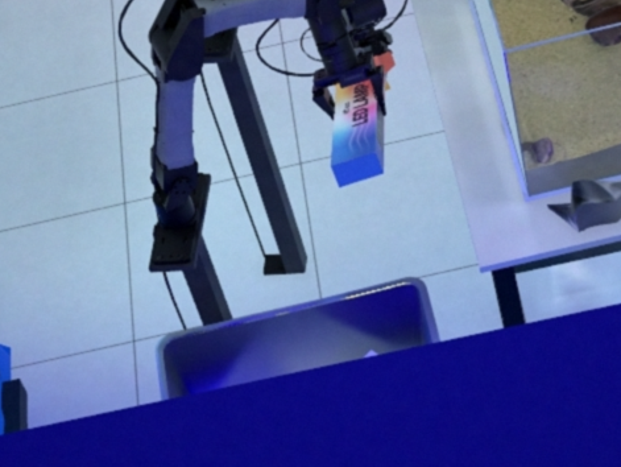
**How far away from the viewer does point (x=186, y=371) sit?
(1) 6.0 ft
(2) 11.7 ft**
2

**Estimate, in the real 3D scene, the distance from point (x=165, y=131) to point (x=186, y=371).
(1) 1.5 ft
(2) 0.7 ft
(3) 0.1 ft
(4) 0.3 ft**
1

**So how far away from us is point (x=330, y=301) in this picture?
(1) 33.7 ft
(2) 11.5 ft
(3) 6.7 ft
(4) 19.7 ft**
2

